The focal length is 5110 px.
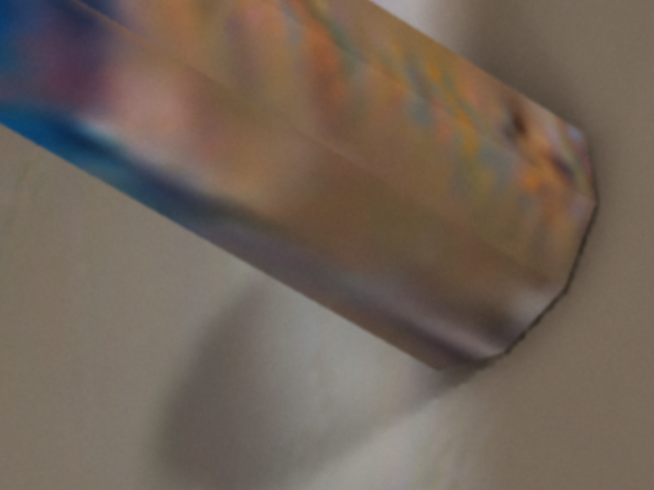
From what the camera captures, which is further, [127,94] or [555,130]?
[555,130]

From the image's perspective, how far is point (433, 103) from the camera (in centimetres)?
56.8

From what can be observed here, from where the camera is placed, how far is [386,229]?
1.865 feet

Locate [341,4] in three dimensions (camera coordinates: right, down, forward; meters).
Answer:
(0.002, -0.027, 0.564)

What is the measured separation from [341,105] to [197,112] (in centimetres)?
1.8

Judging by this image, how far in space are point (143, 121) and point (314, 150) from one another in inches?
0.82

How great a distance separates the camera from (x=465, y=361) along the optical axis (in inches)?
23.16

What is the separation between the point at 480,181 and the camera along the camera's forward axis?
0.573 metres

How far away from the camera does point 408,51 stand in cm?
57.0

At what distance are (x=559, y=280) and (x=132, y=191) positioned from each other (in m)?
0.053

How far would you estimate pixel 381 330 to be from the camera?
58.4cm

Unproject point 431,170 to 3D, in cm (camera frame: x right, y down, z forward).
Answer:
(1.2, -0.8, 56.8)

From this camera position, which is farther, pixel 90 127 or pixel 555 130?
pixel 555 130

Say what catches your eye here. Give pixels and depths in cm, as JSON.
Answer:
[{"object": "small bottle", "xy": [336, 197], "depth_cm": 56.4}]

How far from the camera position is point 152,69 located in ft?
1.789

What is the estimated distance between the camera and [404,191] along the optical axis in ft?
1.857
